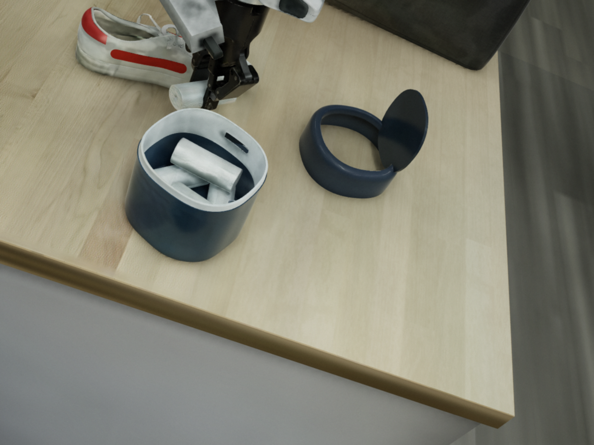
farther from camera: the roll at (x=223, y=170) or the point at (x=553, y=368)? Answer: the point at (x=553, y=368)
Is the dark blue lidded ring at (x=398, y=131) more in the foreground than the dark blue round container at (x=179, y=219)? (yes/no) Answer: No
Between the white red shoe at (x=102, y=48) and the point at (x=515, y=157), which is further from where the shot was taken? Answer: It would be the point at (x=515, y=157).
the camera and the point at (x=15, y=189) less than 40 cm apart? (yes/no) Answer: No
